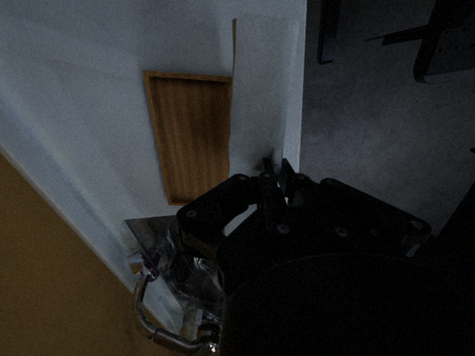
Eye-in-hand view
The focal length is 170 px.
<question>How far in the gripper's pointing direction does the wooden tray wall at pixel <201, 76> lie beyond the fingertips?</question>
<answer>The wooden tray wall at pixel <201, 76> is 7.3 inches ahead.</answer>
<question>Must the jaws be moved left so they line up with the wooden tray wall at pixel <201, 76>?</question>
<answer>yes</answer>
